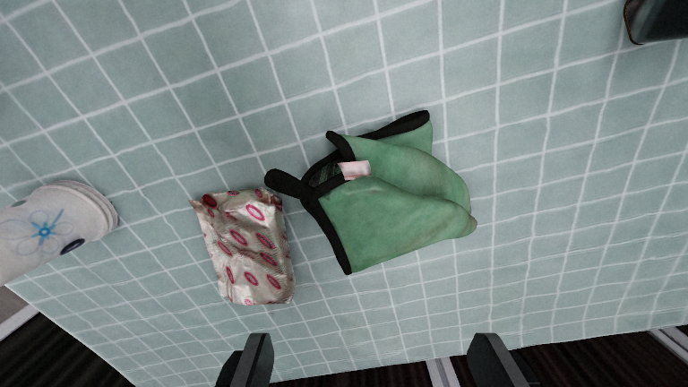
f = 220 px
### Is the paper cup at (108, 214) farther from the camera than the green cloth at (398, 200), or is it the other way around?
The paper cup.

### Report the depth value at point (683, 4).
14.7 cm.

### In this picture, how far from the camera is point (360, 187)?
16.4 cm.

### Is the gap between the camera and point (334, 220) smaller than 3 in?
No.

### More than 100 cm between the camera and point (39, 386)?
No.

